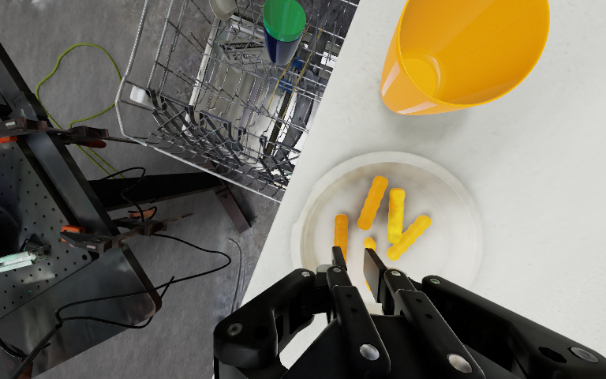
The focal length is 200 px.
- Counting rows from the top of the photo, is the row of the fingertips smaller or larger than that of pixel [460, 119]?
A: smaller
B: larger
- B
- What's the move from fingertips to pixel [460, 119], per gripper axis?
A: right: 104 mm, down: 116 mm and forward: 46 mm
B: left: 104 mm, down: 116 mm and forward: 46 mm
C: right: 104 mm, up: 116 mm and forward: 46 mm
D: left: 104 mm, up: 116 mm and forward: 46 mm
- C
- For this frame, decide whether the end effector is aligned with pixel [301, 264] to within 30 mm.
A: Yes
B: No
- B
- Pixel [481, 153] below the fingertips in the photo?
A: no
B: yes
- A
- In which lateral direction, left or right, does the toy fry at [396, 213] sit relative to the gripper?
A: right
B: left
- A
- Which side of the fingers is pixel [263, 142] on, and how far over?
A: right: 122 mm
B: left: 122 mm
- B
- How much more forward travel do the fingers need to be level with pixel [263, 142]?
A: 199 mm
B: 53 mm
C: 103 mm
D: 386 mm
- A
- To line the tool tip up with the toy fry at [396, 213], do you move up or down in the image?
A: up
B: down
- A
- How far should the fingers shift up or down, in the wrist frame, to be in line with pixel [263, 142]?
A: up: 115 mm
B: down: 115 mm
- A
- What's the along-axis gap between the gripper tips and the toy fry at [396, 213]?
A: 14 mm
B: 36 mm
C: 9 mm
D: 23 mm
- B
